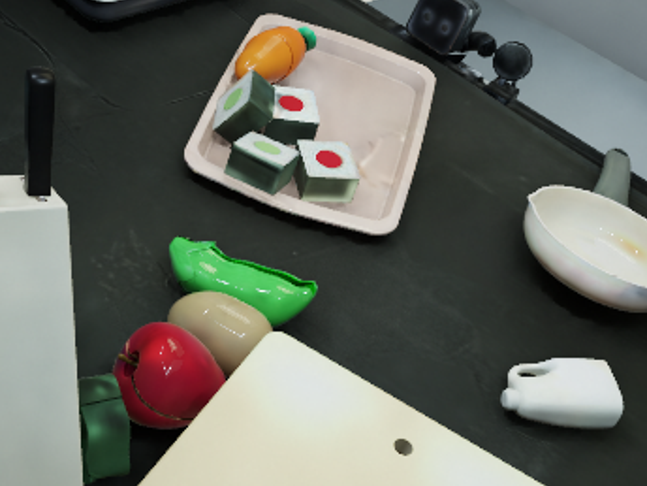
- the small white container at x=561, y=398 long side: 6.9 centimeters
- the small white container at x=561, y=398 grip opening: 4.0 centimeters
